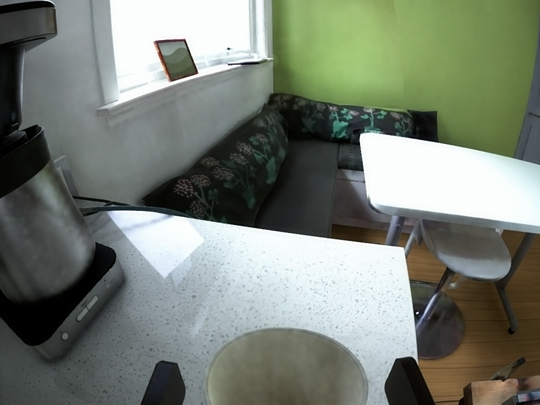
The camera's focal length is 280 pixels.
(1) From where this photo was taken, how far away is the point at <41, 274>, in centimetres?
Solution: About 21.8 cm.
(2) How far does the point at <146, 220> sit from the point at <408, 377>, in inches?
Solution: About 17.9 in.
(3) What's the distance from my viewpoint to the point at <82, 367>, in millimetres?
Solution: About 215 mm.
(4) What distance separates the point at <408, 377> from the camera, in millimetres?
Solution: About 78 mm.
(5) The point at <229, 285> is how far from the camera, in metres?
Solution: About 0.330 m.
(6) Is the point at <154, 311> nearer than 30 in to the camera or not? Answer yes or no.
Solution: Yes.
